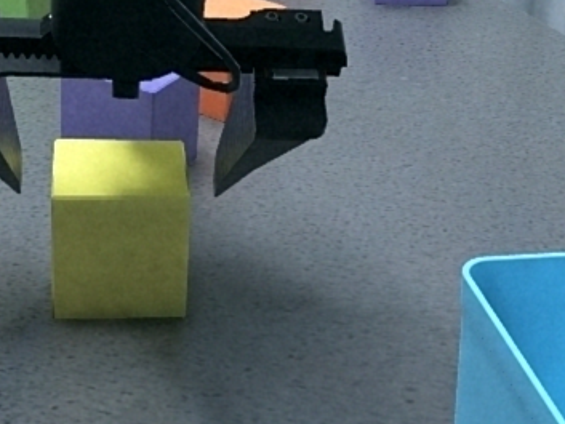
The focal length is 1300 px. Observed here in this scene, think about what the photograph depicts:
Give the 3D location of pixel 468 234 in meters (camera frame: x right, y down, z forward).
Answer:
(0.094, 0.011, 0.651)

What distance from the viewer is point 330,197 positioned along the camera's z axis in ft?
2.215

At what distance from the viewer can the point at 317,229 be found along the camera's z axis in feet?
2.113

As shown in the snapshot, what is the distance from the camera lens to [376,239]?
0.640m

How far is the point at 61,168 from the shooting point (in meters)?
0.551

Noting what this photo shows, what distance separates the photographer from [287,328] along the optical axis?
22.22 inches

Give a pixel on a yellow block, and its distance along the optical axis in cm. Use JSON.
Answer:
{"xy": [125, 248], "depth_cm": 54.5}

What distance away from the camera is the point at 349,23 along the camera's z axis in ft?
2.993

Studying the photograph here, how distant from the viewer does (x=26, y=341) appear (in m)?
0.543

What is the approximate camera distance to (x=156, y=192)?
21.17 inches
